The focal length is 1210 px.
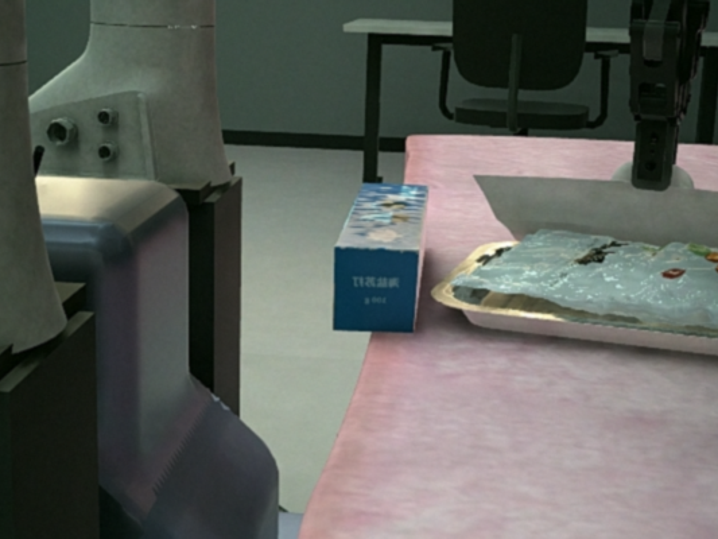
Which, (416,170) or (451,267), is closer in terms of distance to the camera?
(451,267)

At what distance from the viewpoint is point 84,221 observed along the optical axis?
31.71 inches

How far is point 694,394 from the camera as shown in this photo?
0.592m

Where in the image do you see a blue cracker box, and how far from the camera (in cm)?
(365, 254), 66.5 cm

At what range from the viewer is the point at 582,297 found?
689mm

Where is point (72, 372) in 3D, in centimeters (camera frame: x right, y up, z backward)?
(-15.8, -5.7, -66.7)

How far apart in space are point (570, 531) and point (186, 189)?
2.170ft

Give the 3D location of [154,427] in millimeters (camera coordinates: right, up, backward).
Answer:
(-150, -116, -887)

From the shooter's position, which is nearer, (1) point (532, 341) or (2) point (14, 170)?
(2) point (14, 170)

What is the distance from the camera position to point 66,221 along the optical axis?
2.643 ft

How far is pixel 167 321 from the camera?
91.3cm

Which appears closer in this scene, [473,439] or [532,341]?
[473,439]

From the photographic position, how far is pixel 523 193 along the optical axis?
74.8 cm

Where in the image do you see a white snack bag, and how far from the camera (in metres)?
(644,291), 0.685 metres

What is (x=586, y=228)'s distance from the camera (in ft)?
2.600

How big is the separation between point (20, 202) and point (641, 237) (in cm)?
39.6

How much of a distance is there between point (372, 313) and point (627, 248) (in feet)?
0.543

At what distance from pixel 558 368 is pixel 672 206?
0.514ft

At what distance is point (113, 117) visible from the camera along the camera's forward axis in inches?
41.01
